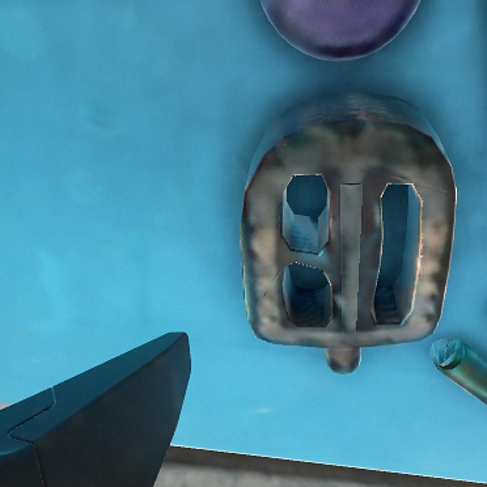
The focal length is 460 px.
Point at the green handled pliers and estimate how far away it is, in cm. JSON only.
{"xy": [456, 351], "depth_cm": 18.4}
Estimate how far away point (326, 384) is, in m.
0.21
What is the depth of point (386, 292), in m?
0.17
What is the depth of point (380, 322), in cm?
15.6
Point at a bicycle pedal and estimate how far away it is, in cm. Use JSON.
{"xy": [378, 126], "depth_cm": 11.1}
